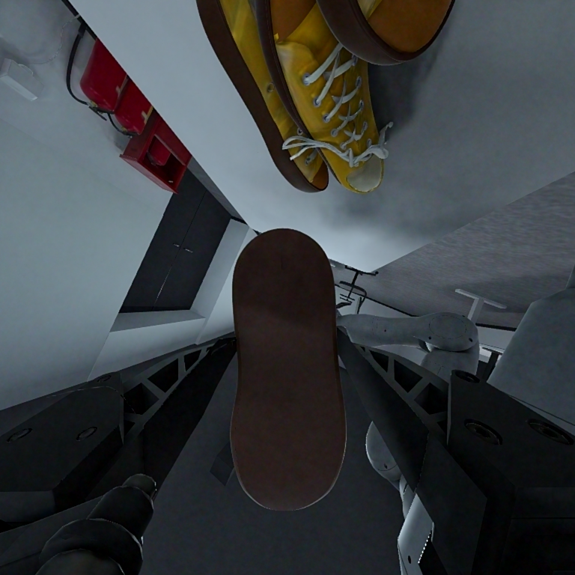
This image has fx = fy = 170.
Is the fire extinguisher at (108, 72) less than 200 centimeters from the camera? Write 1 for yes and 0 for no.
1

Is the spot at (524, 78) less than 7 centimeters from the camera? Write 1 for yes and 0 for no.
0

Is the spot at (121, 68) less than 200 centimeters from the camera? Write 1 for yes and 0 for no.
1

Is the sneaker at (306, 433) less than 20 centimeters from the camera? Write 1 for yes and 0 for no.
1

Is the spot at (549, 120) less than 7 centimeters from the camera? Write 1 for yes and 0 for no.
0

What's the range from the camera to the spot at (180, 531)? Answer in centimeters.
108.5 centimeters

